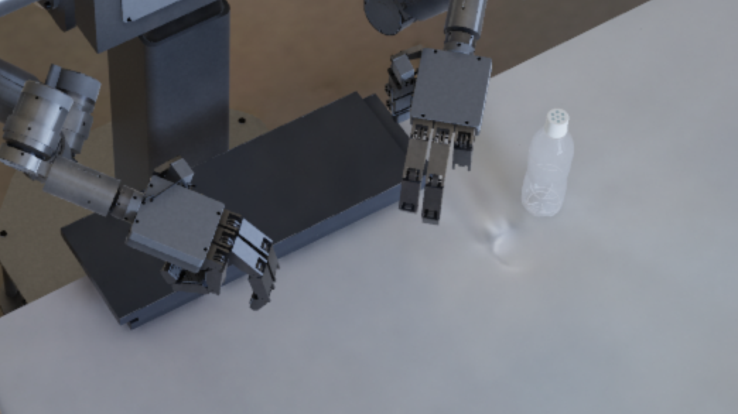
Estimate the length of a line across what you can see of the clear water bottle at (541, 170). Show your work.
Real size ≈ 5.9 cm
Edge pixels: (527, 168), (568, 176)
Apparent size = √((568 - 527)² + (176 - 168)²) = 42 px
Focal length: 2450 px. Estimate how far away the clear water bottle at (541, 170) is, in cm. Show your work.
Depth = focal length · real size / apparent size = 2450 · 5.9 / 42 = 344.2 cm
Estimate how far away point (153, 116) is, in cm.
357.3
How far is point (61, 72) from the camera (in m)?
3.37
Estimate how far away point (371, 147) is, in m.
3.58
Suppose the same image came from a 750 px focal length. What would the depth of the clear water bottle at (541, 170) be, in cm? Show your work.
Depth = focal length · real size / apparent size = 750 · 5.9 / 42 = 105.4 cm
